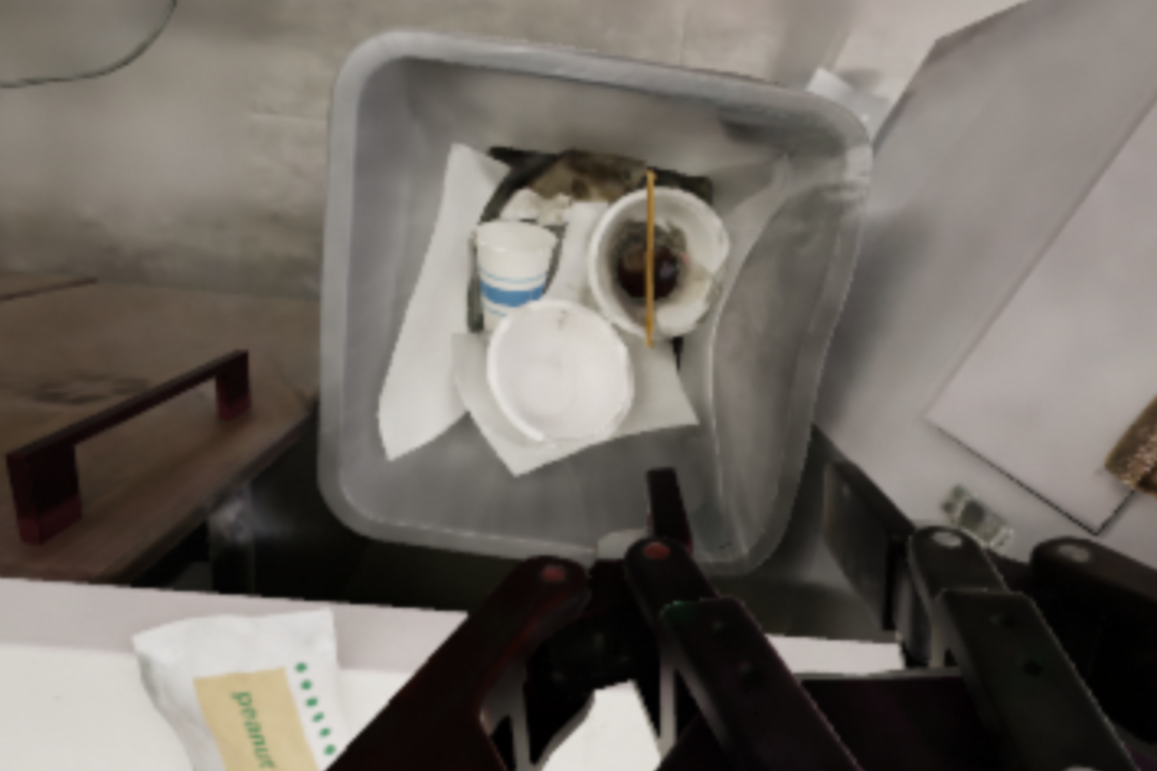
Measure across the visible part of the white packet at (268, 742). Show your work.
Physical span ~ 6.0 cm
Edge pixels: (189, 758), (352, 726)
Apparent span = sqrt((352 - 189)**2 + (758 - 726)**2) = 166 px
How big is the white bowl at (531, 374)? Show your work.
Physical span ~ 15.4 cm
Edge pixels: (486, 374), (634, 374)
Apparent span = 634 - 486 = 148 px
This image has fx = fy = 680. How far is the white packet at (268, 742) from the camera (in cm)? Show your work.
Depth = focal length * physical span / apparent span = 680 * 6.0 / 166 = 24.6 cm
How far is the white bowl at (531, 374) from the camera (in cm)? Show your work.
Depth = focal length * physical span / apparent span = 680 * 15.4 / 148 = 70.8 cm
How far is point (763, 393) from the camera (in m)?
0.579
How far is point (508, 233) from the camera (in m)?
0.761
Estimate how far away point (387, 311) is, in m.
0.598
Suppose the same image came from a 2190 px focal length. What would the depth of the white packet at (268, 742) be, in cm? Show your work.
Depth = focal length * physical span / apparent span = 2190 * 6.0 / 166 = 79.2 cm
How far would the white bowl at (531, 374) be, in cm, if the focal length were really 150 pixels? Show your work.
Depth = focal length * physical span / apparent span = 150 * 15.4 / 148 = 15.6 cm
